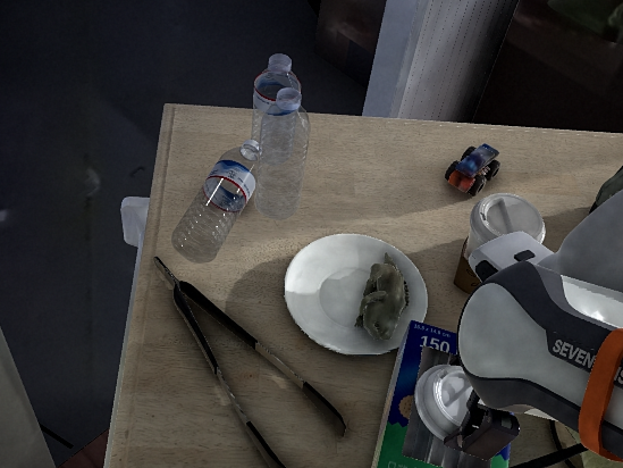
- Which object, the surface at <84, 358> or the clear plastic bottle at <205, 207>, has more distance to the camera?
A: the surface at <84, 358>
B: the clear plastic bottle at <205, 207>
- A
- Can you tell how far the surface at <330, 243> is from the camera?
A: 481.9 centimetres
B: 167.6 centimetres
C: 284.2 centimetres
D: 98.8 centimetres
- D
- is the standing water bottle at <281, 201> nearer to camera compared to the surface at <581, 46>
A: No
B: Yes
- B
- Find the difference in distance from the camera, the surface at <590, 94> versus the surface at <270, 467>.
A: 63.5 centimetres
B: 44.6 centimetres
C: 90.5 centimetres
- C
